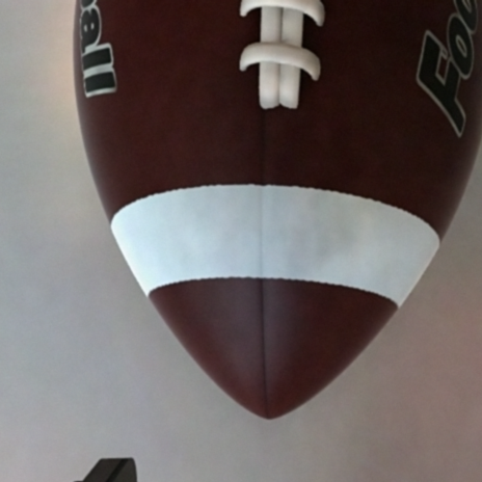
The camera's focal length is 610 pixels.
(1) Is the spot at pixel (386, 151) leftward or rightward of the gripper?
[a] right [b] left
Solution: a
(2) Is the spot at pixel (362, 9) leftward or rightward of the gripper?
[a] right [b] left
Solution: a
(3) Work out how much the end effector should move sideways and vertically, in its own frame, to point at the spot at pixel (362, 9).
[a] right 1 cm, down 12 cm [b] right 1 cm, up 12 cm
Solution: b
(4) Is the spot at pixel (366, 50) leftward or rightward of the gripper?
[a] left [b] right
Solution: b
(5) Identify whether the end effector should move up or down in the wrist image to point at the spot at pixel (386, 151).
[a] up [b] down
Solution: a
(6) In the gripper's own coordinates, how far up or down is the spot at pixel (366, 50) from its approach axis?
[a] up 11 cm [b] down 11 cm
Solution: a
